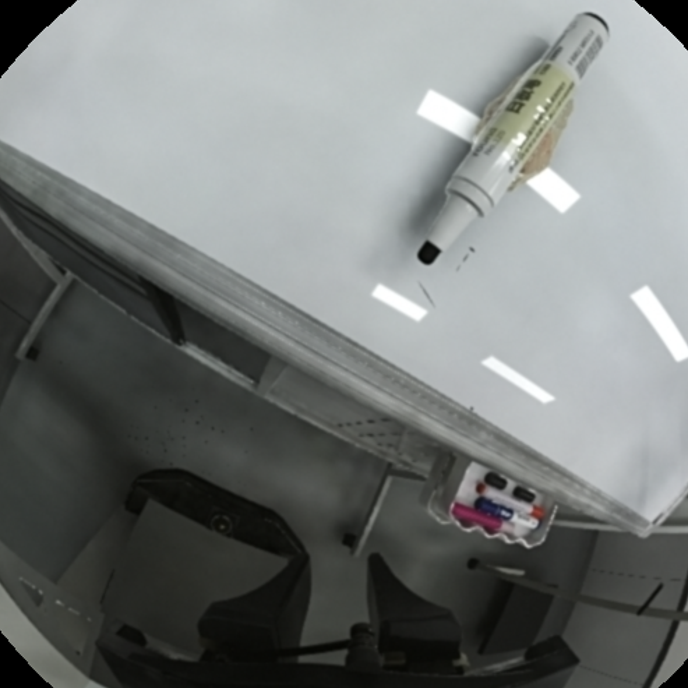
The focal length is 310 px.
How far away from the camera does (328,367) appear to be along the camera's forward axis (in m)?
0.118

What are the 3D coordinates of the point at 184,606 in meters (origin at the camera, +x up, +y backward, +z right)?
(-0.407, -0.317, -0.256)

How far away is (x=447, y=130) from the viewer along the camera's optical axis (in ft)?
0.294

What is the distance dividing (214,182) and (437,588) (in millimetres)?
1282

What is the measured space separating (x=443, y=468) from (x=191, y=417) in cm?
71.9

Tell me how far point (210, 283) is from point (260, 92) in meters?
0.077

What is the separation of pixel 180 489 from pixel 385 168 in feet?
2.834

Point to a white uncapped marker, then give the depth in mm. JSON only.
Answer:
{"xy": [540, 102], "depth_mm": 57}

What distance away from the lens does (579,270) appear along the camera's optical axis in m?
0.104

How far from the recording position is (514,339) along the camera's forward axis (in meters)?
0.117

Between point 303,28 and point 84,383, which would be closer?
point 303,28

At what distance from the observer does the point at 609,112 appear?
2.95 inches

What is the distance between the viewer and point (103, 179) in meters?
0.096

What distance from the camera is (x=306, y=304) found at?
0.115 meters

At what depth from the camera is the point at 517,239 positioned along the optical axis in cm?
10.2

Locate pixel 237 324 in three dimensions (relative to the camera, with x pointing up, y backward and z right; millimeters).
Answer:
(8, -113, -40)

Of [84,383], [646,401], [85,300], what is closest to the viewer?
[646,401]
